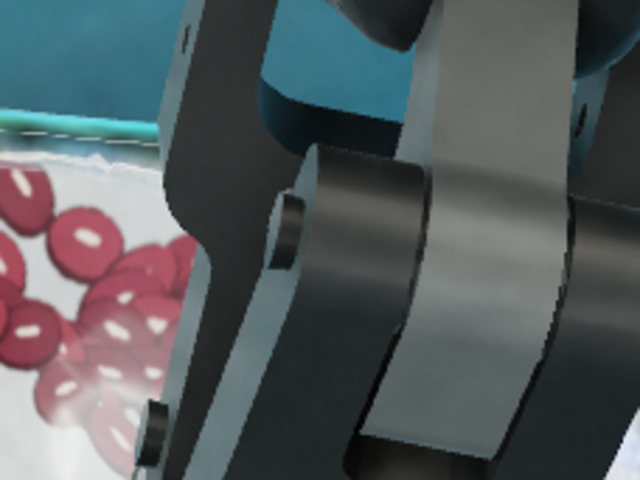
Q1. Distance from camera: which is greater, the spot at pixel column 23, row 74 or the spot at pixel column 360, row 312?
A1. the spot at pixel column 23, row 74

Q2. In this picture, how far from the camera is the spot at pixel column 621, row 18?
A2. 42.4 cm

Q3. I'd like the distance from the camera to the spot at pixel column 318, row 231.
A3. 40.5 cm

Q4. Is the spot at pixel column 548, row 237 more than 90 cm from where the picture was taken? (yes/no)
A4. no

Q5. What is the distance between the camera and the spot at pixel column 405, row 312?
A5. 40.9 cm

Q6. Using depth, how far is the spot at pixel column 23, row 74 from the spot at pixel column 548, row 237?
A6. 23.3 cm

